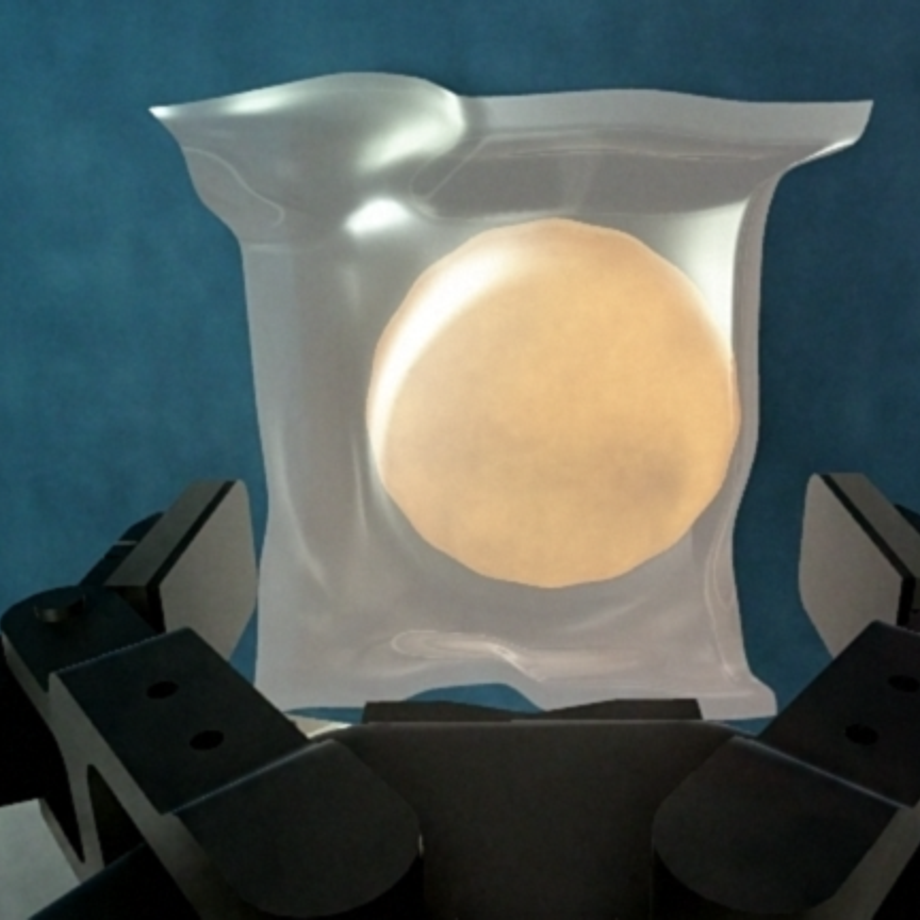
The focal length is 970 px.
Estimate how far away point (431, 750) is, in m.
0.08
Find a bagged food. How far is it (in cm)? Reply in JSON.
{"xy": [495, 260], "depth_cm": 16.2}
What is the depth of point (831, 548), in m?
0.14
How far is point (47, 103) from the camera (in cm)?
18.1
